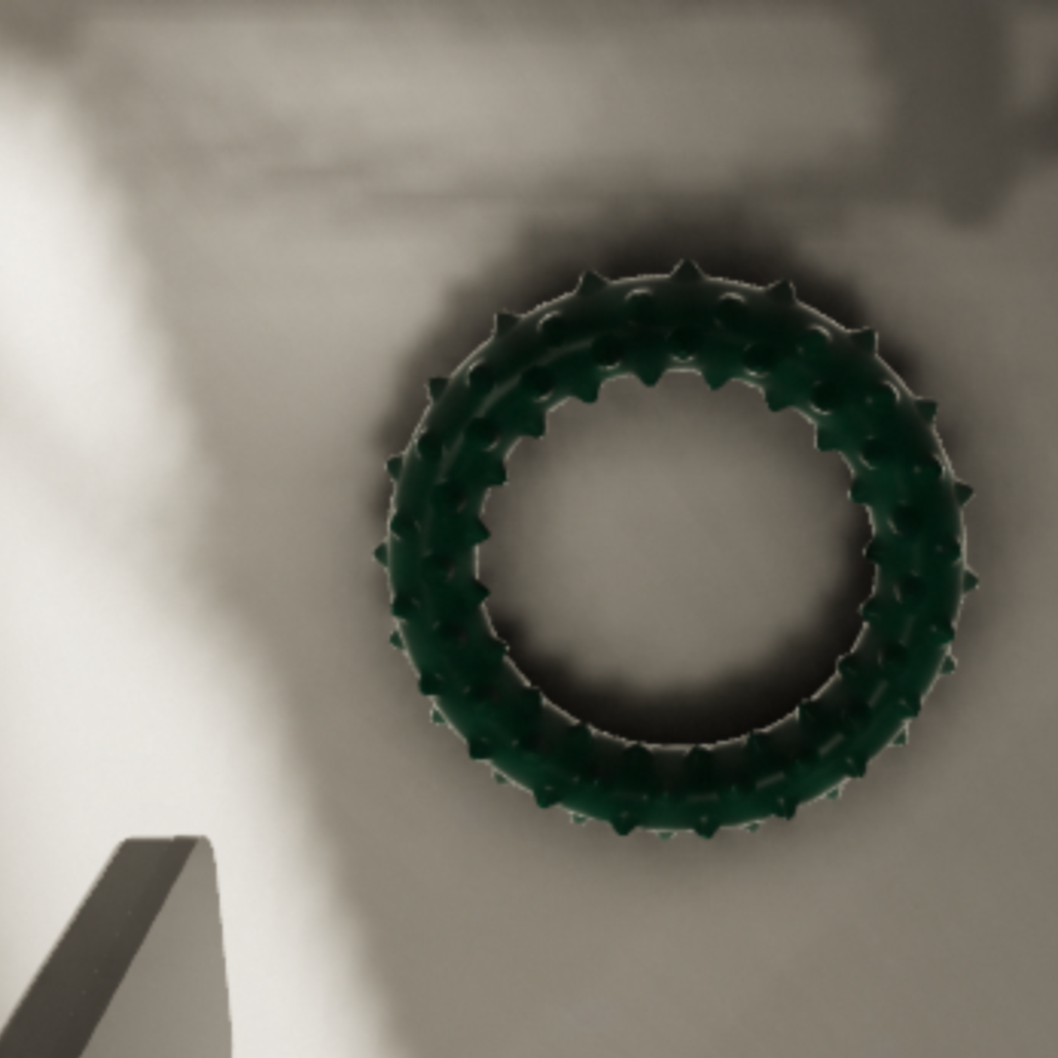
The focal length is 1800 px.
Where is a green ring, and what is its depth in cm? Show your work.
Pixel: (547, 364)
Edges: (390, 587), (962, 515)
Size in the image = √((962 − 390)² + (587 − 515)²) = 577 px
True size ≈ 5.9 cm
Distance = focal length × true size / size in the image = 1800 × 5.9 / 577 = 18.4 cm
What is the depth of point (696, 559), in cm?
19.5
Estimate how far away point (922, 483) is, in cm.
18.1
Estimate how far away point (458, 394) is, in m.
0.179
